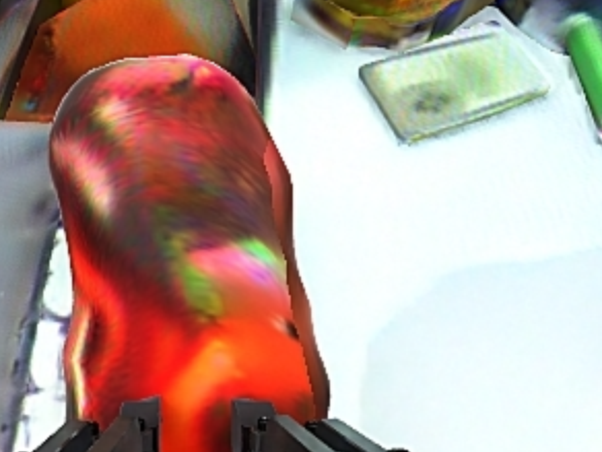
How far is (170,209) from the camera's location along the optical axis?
24.9 cm

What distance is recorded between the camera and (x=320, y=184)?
1.400 ft

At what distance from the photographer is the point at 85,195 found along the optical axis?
251mm

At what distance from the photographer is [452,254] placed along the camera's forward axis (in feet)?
1.372

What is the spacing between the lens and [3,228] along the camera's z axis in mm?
386

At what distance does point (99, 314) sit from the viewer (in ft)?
0.778

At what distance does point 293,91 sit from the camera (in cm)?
47.0

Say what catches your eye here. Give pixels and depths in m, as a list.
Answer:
- pale green slab [495,85]: 0.509 m

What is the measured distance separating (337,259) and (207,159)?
155 mm

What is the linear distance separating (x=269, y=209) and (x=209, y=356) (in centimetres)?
8.4

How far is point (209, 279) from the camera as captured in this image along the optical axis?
9.38 inches

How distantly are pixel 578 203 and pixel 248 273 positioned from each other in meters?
0.345

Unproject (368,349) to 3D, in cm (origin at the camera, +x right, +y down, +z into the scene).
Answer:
(4.4, 7.8, 36.8)

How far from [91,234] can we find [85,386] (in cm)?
6.7

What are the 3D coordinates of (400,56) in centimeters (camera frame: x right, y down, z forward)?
(9.1, -14.7, 50.3)
